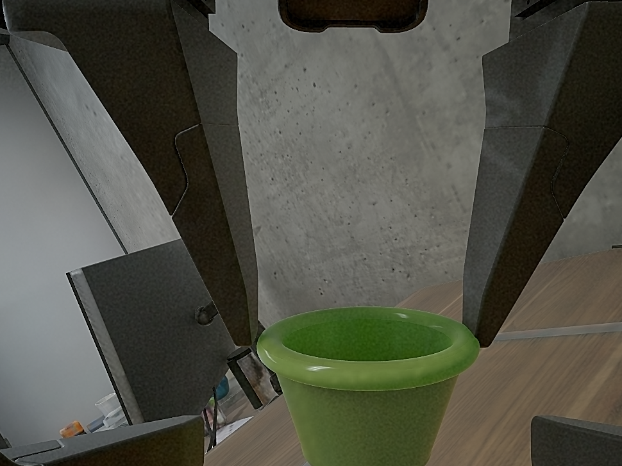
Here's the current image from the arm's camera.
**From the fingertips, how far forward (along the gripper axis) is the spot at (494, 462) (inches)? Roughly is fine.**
About 12 in, forward only.

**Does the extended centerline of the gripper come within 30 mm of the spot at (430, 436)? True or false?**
true

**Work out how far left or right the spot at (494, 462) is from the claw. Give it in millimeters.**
Maybe 118 mm to the right.

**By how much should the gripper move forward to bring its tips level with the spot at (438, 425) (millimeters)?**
10 mm from the fingertips.

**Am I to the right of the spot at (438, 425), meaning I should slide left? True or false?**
false

